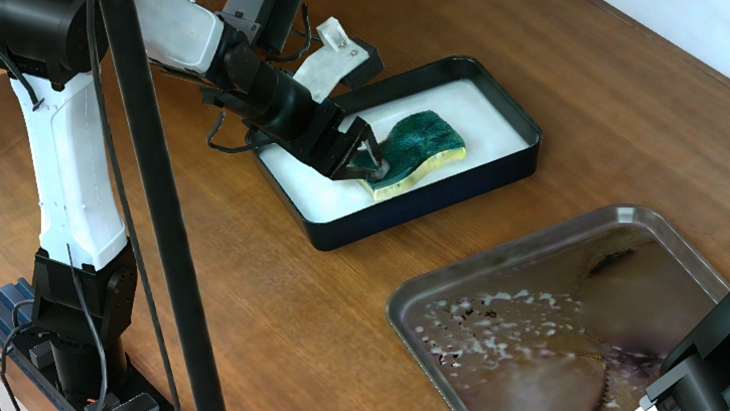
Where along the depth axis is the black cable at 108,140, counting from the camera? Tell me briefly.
1.61 m.

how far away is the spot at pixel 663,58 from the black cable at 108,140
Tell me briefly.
Estimated: 0.95 m.

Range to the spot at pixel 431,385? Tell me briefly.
2.04 m from the camera.

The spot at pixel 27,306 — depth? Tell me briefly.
That's 2.16 m.

